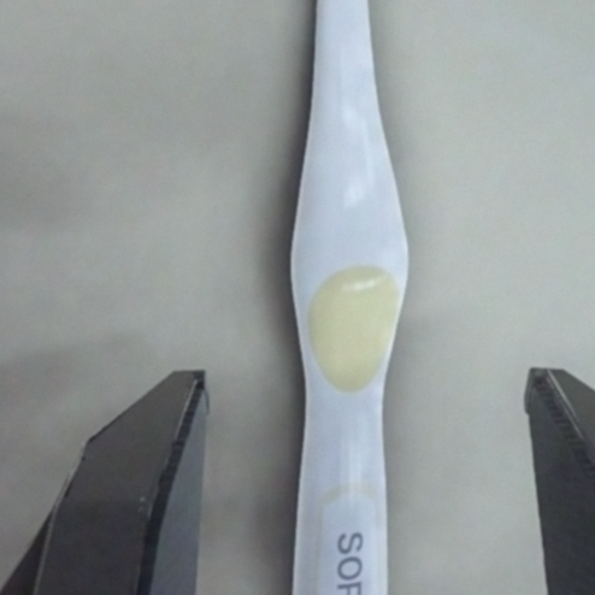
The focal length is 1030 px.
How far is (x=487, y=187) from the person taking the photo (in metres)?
0.129

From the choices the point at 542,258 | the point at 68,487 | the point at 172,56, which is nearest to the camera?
the point at 68,487

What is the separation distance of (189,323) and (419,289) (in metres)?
0.030

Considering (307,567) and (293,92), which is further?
(307,567)

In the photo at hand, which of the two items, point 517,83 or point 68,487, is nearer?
point 68,487

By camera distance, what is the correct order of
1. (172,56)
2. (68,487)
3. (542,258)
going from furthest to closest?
(542,258)
(172,56)
(68,487)

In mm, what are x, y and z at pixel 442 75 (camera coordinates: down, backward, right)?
(-26, -120, 17)

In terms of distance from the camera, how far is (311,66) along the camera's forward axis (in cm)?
11.7

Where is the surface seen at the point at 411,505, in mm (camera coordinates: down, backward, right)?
(31, -155, 17)

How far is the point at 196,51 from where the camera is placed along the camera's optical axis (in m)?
0.114

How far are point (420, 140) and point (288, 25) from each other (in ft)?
0.071

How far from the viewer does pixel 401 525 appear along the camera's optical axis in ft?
0.514

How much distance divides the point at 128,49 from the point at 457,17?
37mm

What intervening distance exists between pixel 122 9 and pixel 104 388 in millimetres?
49

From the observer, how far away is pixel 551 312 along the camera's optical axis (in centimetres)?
14.1

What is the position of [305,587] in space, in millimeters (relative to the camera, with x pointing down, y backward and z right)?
(41, -146, 1)

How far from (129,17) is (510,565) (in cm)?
10.5

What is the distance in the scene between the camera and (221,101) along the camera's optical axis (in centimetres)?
11.8

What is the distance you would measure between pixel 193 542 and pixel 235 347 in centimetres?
4.0

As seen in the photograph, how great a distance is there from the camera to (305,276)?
0.118 metres

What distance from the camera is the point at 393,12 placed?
0.380ft

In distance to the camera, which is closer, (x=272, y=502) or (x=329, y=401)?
(x=329, y=401)

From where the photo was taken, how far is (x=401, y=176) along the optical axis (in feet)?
0.414
